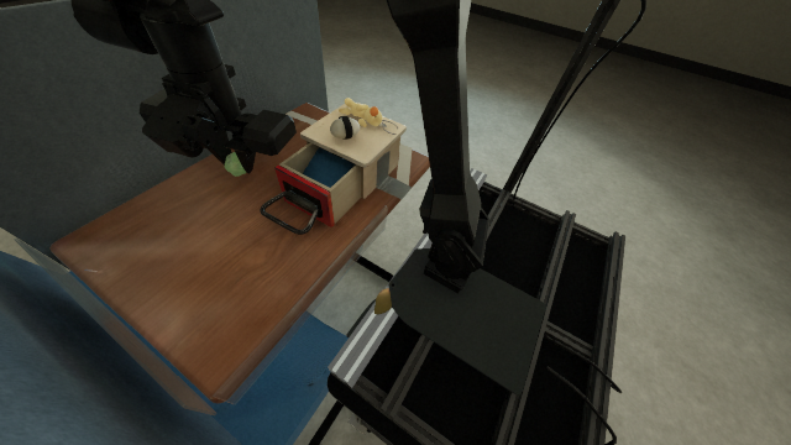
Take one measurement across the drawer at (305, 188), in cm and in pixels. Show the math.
Real size ~ 13.8 cm
Endpoints: (276, 175), (348, 209)
Apparent size = sqrt((348 - 276)**2 + (209 - 175)**2) = 80 px
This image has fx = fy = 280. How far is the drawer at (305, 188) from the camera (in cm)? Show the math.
Depth = focal length * real size / apparent size = 280 * 13.8 / 80 = 48.3 cm
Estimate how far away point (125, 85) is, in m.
0.450
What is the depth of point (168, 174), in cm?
56.9
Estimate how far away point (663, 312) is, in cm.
121.4
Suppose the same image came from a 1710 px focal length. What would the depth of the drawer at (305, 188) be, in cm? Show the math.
Depth = focal length * real size / apparent size = 1710 * 13.8 / 80 = 295.0 cm
